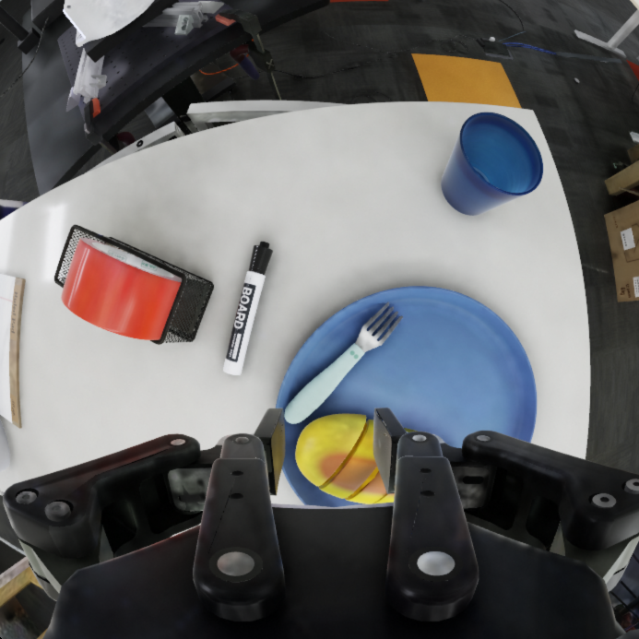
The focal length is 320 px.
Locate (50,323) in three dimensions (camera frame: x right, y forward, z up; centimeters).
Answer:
(-33.7, 29.9, -0.8)

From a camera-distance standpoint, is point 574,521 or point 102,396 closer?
point 574,521

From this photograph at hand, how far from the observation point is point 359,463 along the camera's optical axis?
0.239 metres

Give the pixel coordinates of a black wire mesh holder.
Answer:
(136,253)

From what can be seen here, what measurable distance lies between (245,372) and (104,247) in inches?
6.76

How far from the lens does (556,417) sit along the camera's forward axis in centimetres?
26.7

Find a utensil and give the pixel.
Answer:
(320,391)

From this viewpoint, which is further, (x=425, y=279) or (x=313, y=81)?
(x=313, y=81)

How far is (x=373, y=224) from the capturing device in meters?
0.279

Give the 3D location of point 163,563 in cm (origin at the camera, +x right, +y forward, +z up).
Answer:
(-2.4, 3.5, -3.8)

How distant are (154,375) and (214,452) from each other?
243 mm

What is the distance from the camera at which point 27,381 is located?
0.302 meters

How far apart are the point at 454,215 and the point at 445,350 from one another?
0.129 m

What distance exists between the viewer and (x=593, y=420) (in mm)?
1250

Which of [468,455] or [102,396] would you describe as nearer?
[468,455]

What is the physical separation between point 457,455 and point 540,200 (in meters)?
0.319

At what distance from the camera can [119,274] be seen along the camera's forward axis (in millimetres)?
182

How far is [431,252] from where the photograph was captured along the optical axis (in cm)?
27.6

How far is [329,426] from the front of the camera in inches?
10.11

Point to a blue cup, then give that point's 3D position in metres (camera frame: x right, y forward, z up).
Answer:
(492,169), at (0.168, 0.253, 0.145)
